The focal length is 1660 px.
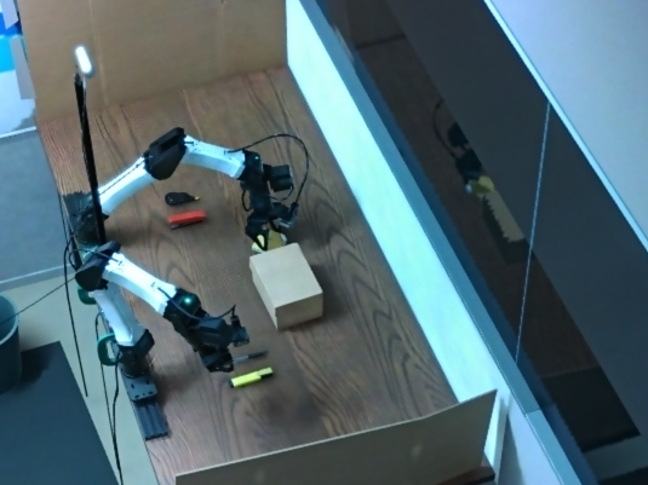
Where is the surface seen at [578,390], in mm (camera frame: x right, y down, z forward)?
(544, 316, 3550)

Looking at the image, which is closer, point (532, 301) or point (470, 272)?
point (532, 301)

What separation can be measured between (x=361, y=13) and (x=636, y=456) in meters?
1.585

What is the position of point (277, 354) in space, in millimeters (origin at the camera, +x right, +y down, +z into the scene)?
(-123, 301, 4430)

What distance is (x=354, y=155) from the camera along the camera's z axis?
15.470ft

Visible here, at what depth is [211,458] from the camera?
4.205 m

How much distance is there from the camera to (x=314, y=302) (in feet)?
14.623

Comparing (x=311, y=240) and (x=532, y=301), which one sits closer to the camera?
(x=532, y=301)

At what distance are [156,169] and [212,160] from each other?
15.2cm

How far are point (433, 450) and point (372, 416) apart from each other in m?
0.324

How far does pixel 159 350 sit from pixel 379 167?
77.1 cm

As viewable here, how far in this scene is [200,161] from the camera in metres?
4.464

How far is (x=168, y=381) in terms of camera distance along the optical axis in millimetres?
4371

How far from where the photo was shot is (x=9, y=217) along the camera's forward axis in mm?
5326

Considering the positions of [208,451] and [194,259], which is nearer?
[208,451]

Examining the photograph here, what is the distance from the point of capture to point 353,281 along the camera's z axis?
460.4 centimetres

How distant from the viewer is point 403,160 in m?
4.370
